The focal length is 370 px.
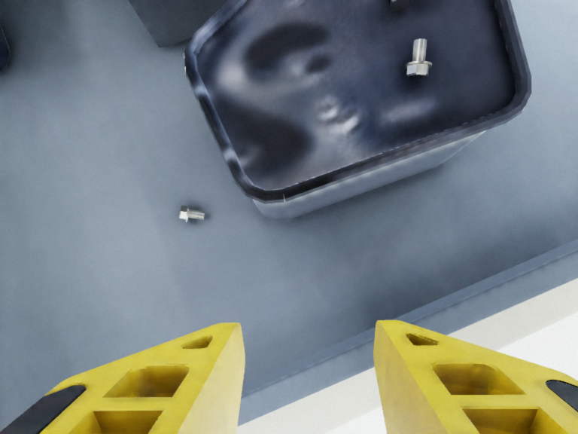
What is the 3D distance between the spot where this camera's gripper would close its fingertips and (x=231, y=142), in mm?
123

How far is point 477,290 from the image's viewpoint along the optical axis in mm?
223

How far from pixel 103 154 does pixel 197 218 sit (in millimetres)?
90

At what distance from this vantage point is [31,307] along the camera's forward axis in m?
0.268

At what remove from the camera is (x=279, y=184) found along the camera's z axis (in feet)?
0.604

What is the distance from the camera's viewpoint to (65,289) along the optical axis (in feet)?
0.880

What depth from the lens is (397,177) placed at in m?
0.250

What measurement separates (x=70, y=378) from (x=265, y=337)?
19.8cm

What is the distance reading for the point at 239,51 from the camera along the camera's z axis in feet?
0.648

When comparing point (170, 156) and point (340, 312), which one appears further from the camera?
point (170, 156)

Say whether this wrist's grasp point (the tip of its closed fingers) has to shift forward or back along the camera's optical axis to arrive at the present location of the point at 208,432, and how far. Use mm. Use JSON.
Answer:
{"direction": "back", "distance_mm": 28}

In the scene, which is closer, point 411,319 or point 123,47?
point 411,319

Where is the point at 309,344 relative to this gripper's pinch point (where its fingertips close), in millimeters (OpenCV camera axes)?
(9, 56, 160)

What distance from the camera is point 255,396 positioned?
210 millimetres

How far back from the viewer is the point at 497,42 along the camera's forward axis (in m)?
0.189

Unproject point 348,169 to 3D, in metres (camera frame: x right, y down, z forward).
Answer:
(0.028, -0.023, 0.177)

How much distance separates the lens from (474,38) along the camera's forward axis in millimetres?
190

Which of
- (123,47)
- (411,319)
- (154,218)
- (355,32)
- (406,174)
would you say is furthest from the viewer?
(123,47)

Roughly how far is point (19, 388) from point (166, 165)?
0.184 meters

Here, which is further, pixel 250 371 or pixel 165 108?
pixel 165 108

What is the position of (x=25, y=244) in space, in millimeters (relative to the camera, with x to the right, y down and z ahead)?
(-194, 20, 276)

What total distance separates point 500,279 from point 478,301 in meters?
0.029

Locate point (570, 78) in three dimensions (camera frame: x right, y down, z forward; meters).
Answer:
(0.203, -0.100, 0.270)

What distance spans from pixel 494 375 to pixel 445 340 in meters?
0.011

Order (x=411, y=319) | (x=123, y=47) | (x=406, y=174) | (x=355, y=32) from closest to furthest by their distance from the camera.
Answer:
1. (x=355, y=32)
2. (x=411, y=319)
3. (x=406, y=174)
4. (x=123, y=47)

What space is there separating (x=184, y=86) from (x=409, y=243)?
0.672ft

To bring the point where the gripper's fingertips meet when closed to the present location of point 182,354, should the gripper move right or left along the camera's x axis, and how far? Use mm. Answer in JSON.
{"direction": "left", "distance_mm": 25}
